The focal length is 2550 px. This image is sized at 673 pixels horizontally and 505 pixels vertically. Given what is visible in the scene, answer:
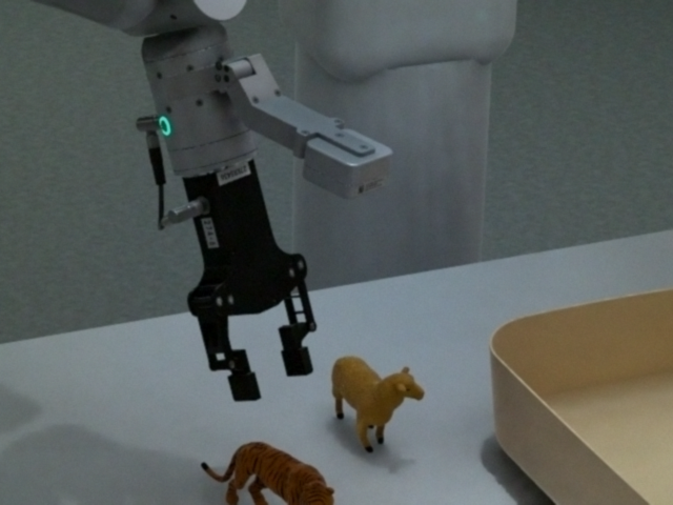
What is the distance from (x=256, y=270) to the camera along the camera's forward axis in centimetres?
164.5

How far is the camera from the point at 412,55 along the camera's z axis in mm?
2116

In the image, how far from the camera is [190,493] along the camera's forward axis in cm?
169.3

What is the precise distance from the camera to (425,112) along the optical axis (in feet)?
7.009

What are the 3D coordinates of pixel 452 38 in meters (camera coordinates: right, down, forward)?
(0.097, -0.178, 2.123)

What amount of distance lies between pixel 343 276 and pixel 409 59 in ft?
0.686

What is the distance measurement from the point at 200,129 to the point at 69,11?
0.111 metres

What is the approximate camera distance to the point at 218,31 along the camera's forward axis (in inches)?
63.53

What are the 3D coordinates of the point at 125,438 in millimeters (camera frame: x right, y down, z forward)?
(-146, 128, 1763)

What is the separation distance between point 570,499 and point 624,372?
0.197m

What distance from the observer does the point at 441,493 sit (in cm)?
169.7

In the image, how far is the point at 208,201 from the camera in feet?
5.336

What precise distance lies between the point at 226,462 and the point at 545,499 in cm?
21.8

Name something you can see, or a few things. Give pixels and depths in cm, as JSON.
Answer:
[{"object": "tan animal toy", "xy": [352, 388], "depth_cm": 173.9}, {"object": "orange tiger toy", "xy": [307, 481], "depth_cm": 160.9}]

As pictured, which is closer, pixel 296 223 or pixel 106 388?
pixel 106 388

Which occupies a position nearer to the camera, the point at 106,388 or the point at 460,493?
the point at 460,493

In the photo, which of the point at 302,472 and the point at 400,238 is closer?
the point at 302,472

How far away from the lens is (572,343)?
5.849 feet
